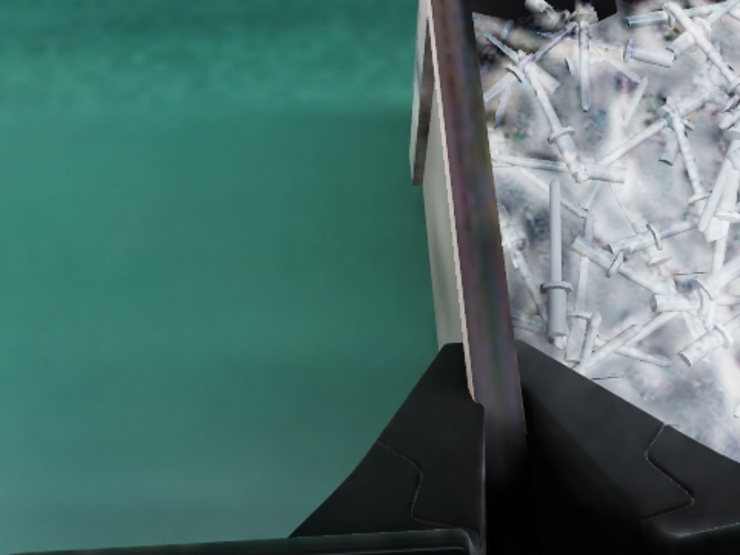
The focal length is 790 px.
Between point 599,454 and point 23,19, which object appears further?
point 23,19

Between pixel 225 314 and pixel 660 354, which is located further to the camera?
pixel 225 314

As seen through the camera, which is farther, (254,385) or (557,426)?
(254,385)

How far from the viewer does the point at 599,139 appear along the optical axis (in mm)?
136

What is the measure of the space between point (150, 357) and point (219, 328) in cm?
2.2

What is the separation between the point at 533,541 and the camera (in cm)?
8.2

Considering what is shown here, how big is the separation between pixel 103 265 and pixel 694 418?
0.179 meters

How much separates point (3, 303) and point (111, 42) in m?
0.094

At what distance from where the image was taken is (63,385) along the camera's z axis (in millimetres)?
230

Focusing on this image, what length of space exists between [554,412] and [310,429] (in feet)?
0.488

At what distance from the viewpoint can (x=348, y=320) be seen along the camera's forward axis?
23.3 cm

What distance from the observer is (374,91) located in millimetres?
256

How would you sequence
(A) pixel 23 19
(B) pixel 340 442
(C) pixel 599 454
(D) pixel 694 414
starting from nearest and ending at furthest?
1. (C) pixel 599 454
2. (D) pixel 694 414
3. (B) pixel 340 442
4. (A) pixel 23 19

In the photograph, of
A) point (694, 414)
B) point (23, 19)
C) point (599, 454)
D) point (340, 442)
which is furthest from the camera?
point (23, 19)

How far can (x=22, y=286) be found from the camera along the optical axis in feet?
0.786

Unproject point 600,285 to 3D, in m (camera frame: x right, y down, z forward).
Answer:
(0.038, 0.001, 0.130)

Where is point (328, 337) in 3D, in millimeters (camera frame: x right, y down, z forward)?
(-12, 18, 231)

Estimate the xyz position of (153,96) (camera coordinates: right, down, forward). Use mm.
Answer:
(-71, -60, 259)

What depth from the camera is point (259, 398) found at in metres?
0.227

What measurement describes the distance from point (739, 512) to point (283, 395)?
0.175 metres

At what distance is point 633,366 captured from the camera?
0.126 metres

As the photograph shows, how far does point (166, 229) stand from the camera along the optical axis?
24.4 cm

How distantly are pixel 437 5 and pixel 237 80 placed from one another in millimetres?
169
